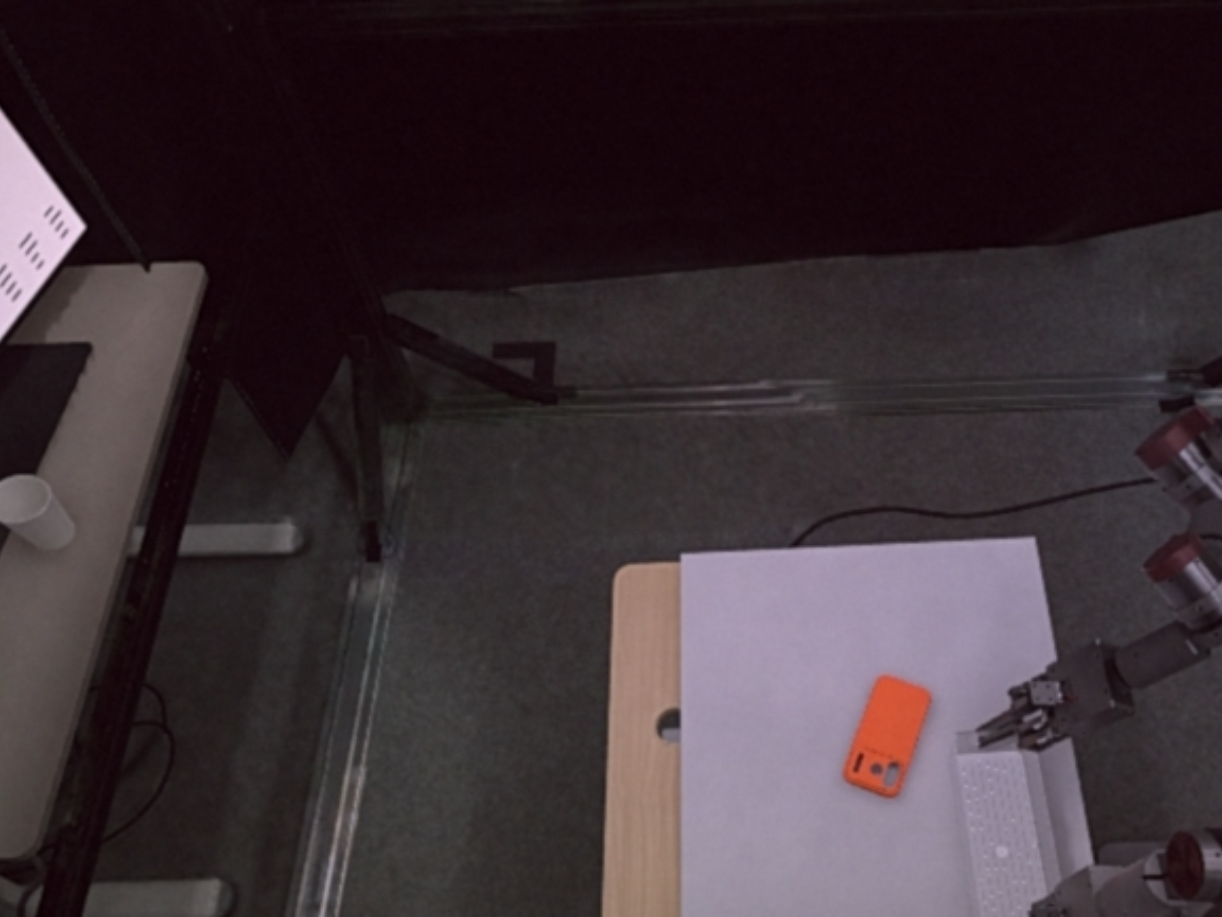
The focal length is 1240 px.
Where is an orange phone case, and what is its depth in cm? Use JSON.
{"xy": [896, 707], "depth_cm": 161.0}
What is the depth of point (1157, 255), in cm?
289.6
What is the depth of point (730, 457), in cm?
263.9
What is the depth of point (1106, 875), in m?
1.243
